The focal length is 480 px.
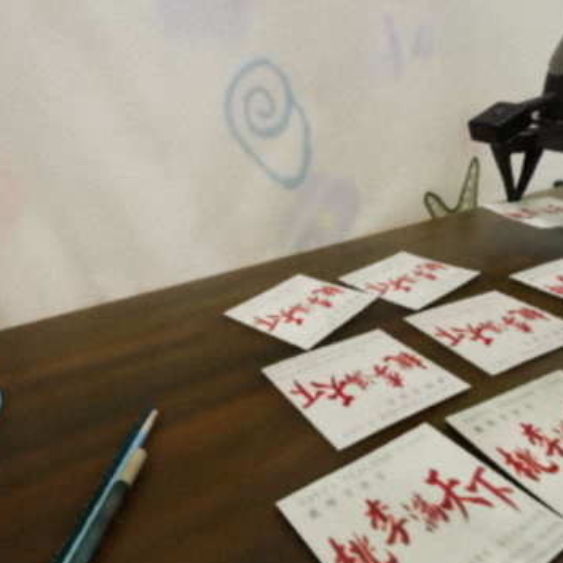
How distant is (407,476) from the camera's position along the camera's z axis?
251 mm

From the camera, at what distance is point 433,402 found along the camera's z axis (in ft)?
0.992

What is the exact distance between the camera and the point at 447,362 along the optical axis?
0.347 meters

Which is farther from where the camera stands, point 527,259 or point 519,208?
point 519,208

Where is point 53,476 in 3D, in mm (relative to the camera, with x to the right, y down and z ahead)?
(-124, 106, 254)

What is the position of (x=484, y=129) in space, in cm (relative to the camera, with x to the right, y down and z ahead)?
(19.6, -14.6, 47.7)

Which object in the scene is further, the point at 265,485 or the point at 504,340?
the point at 504,340

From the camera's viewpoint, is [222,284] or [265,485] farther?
[222,284]

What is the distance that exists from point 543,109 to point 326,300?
29.4cm

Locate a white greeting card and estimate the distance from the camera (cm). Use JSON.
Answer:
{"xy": [525, 211], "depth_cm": 55.8}

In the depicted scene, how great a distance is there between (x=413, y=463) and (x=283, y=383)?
0.099 meters

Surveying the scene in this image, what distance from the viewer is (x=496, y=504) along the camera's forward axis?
0.234 meters

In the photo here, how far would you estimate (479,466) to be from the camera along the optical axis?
25.7 cm

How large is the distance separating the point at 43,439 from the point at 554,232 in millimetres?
586

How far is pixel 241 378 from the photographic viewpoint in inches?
13.07

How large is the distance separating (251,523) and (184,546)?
0.032 meters

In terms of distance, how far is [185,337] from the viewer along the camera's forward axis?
0.383 metres

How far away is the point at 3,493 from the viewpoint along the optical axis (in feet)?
0.798
